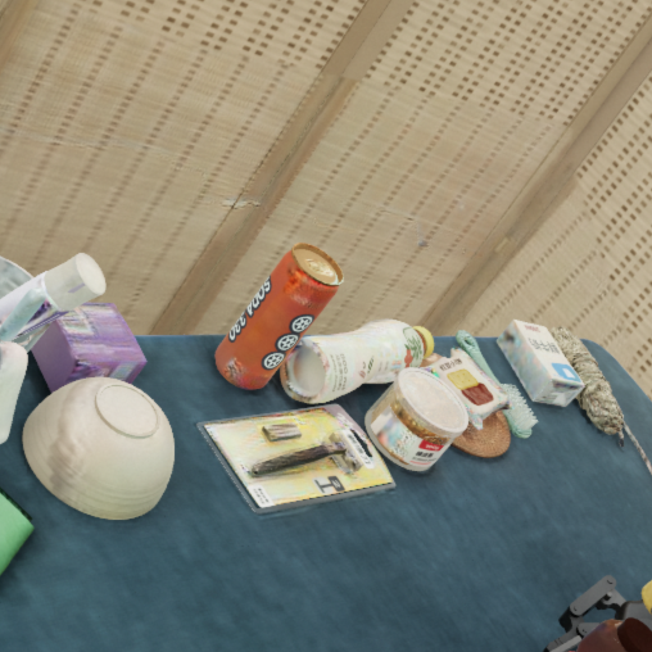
The image puts the packaged razor at (298,451) at a depth of one hundred centimetres.
The image puts the white bottle at (342,354) at a depth of one hundred eight centimetres.
The image puts the spot at pixel (565,257) at a depth of one hundred ninety-nine centimetres.
The image puts the orange drink can at (290,291) at a depth of ninety-nine centimetres.
The image puts the beige bowl at (104,429) at a depth of eighty-three centimetres.
